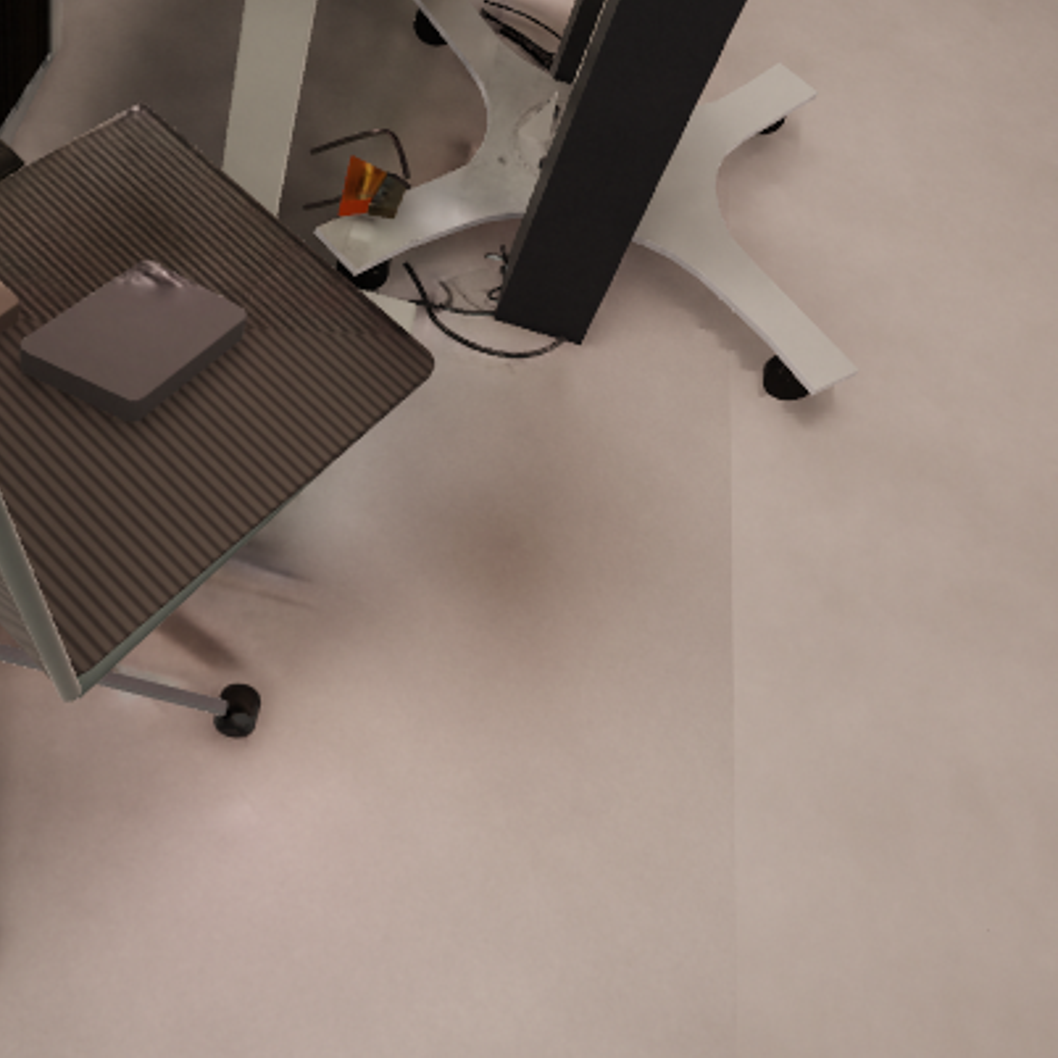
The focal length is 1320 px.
1. Would you mind estimating how wide the grey box near (188, 322) is (cm)?
17.5
